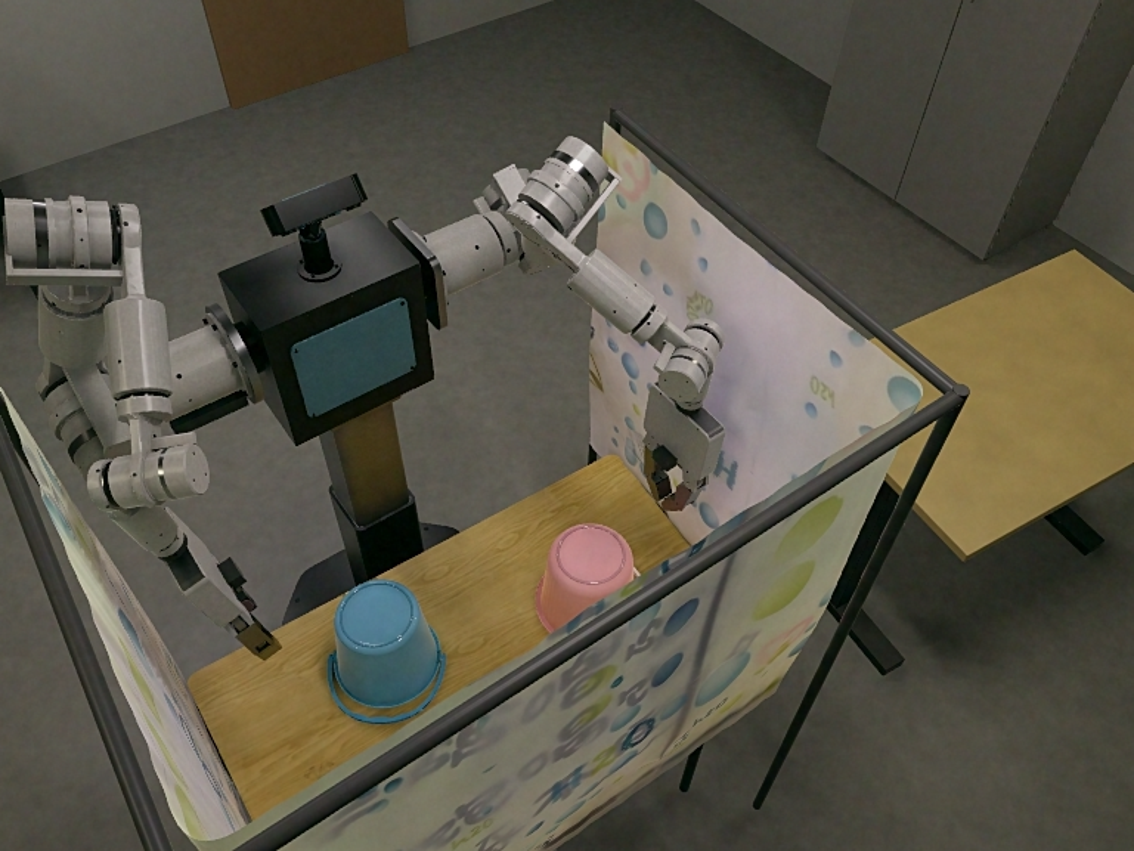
- the blue plastic bucket at column 403, row 652 real width: 0.21 metres.
- the blue plastic bucket at column 403, row 652 distance from lens: 1.74 metres.
